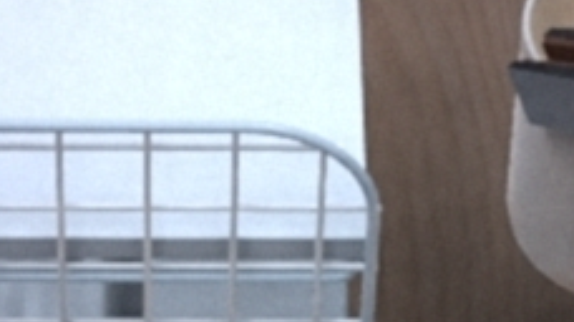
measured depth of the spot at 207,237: 1131 millimeters
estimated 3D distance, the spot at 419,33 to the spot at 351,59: 292 millimeters
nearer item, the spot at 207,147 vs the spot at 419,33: the spot at 207,147
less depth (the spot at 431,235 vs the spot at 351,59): the spot at 351,59
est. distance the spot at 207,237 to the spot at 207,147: 42 millimeters
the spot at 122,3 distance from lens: 1192 millimeters
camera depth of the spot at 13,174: 1145 millimeters
